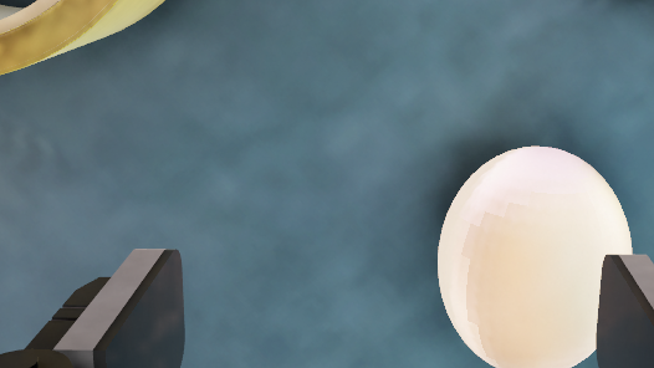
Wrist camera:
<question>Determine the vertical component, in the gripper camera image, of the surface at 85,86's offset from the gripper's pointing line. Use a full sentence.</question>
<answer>On the wrist cam picture, the surface at 85,86 is away from where the fingers aim, vertically, by 21 mm up.</answer>
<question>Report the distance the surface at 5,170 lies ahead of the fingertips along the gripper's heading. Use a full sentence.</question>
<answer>In the gripper's forward direction, the gap from the tips to the surface at 5,170 measures 90 mm.</answer>
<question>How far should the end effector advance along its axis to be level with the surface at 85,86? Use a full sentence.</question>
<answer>Counting only the direction the gripper points, the surface at 85,86 is ahead of the jaw tips by 90 mm.</answer>
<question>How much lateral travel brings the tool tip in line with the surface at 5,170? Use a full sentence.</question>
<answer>To be in line with the surface at 5,170, the fingertips should slide 107 mm to the left.</answer>
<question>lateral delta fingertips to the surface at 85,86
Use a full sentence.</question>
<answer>The left/right gap between the gripper fingers and the surface at 85,86 measures 84 mm to the left.</answer>
